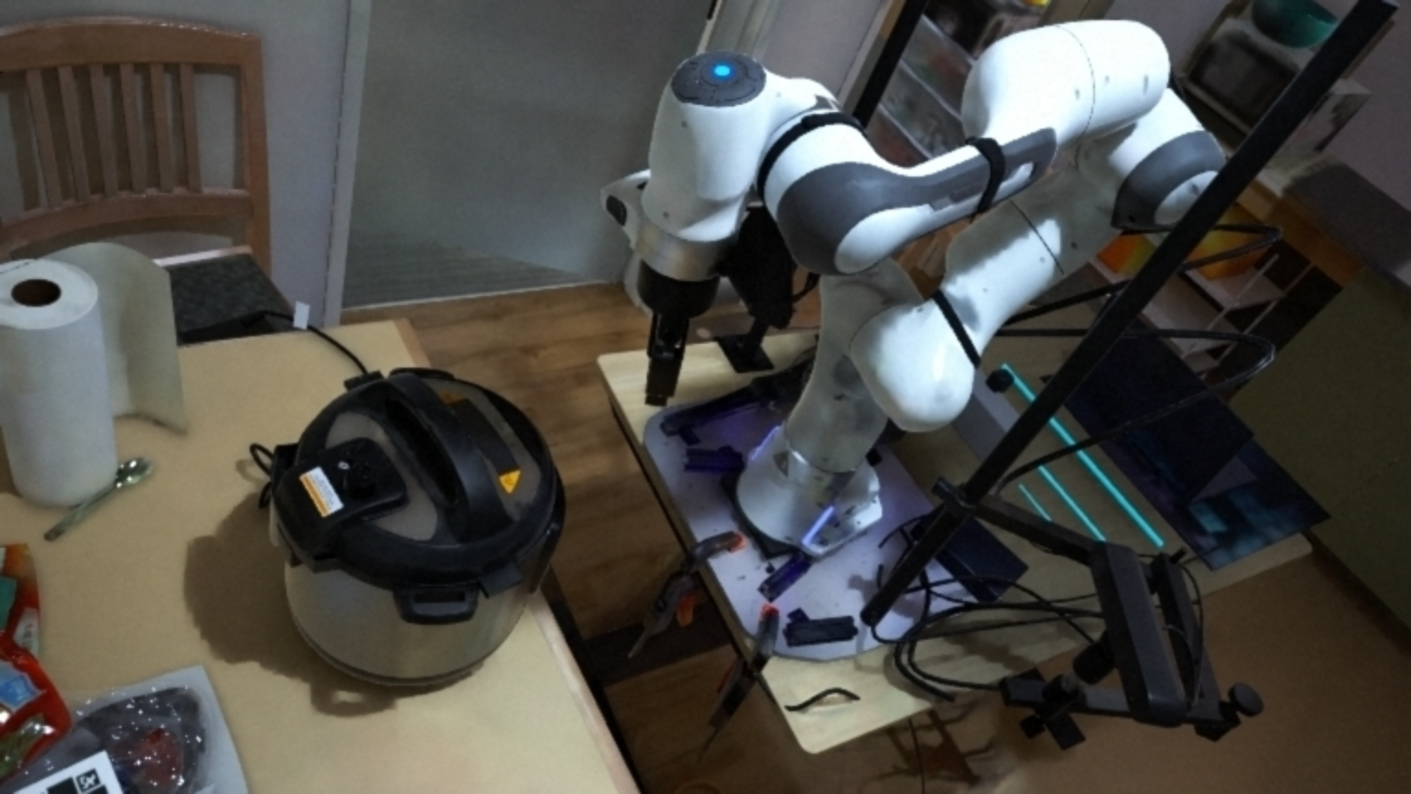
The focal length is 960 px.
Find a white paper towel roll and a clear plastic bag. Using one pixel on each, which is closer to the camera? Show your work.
White paper towel roll: at (101, 357), depth ≈ 101.9 cm
Clear plastic bag: at (157, 756), depth ≈ 91.7 cm
Compare the depths: 91.7 < 101.9
Closer to the camera: clear plastic bag
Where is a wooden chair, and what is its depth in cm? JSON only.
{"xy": [208, 306], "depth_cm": 175.9}
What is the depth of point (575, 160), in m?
2.639
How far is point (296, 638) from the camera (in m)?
1.091
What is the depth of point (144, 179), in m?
1.763
